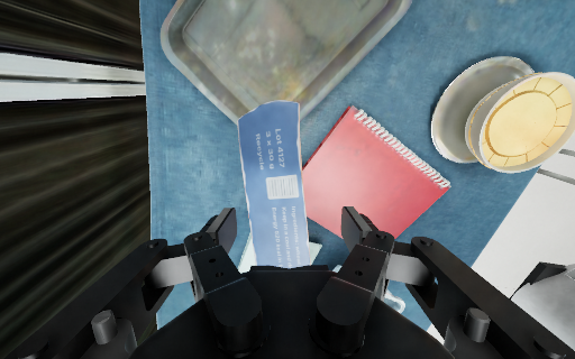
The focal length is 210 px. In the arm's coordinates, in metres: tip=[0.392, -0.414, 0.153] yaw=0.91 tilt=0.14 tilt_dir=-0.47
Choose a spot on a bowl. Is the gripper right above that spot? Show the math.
Bowl: pixel (560, 144)
Going straight down, the gripper lands at: (286, 173)
Offset right in the picture: about 0.344 m
Offset up in the picture: about 0.018 m
Picture right, in the arm's axes = (cos(yaw), sin(yaw)) = (cos(0.91), sin(0.91)) = (0.614, 0.790)
Picture up, in the arm's axes = (-sin(yaw), cos(yaw)) = (-0.790, 0.614)
Move = offset right * picture right + offset up * picture up = 0.344 * (0.614, 0.790) + 0.018 * (-0.790, 0.614) = (0.197, 0.283) m
Goal = tip + move = (0.392, -0.414) + (0.197, 0.283) = (0.589, -0.131) m
Length of the move = sqrt(0.197^2 + 0.283^2) = 0.345 m
Lined up (within 0.02 m)? 0.345 >= 0.02, so no
